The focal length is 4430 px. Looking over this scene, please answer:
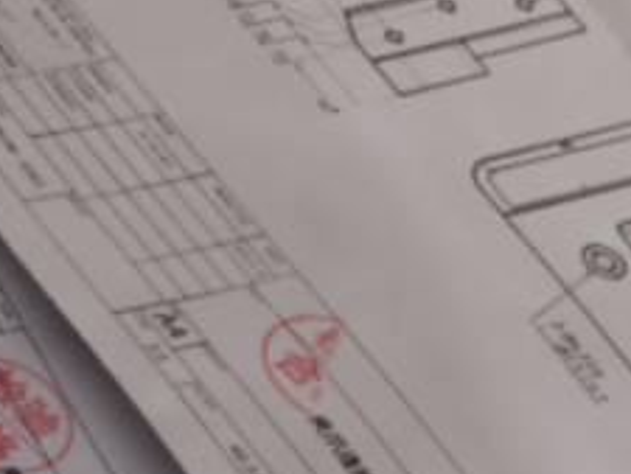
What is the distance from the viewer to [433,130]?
0.754m

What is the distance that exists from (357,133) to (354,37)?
0.083 feet

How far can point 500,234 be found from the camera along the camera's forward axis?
0.739m

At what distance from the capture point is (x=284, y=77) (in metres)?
0.751

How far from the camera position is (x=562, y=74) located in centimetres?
77.7

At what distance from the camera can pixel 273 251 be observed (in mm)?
715

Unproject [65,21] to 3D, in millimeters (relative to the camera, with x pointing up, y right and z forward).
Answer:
(36, -42, 742)

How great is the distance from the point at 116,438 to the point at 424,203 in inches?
3.29

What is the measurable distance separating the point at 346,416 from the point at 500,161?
0.262 feet

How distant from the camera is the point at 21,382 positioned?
683mm

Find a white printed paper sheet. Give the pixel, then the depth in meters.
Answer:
(374,74), 0.760 meters

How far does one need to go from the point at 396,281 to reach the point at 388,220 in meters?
0.015

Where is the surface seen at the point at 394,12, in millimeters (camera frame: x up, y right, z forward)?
(39, 14, 774)

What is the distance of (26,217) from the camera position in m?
0.698

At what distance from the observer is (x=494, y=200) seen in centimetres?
74.6
